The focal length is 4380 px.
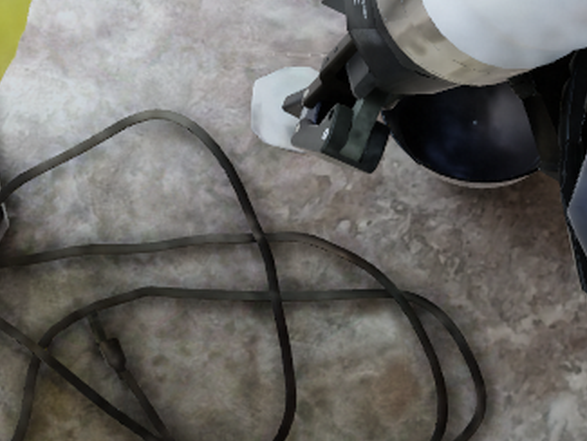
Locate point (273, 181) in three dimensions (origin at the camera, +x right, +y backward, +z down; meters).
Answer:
(-0.009, -2.092, -0.019)

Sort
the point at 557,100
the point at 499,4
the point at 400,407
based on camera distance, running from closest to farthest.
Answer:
the point at 499,4, the point at 557,100, the point at 400,407

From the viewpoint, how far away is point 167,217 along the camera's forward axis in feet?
6.85

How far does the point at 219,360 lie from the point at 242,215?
0.236 feet

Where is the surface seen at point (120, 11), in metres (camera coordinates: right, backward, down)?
(-0.084, -2.117, -0.101)

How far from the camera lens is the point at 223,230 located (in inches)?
82.11

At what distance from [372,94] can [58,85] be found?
222 millimetres

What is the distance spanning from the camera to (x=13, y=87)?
210.7cm

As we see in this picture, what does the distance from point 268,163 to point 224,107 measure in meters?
0.04

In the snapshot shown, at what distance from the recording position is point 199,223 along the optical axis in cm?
208.7

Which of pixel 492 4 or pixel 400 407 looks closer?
pixel 492 4

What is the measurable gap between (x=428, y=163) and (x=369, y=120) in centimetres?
15.3

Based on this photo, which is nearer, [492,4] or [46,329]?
[492,4]

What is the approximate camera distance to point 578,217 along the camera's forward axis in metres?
1.78

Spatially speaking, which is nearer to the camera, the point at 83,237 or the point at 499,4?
the point at 499,4

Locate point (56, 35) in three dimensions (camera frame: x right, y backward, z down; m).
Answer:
(-0.114, -2.114, -0.089)

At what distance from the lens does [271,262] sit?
2053mm

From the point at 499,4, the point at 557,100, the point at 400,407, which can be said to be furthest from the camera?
the point at 400,407

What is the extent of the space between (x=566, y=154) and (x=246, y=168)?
257mm

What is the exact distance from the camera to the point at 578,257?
1.88m

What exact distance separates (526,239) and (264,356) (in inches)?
5.38

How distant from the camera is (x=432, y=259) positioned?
208.0 centimetres

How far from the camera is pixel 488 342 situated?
6.787 ft
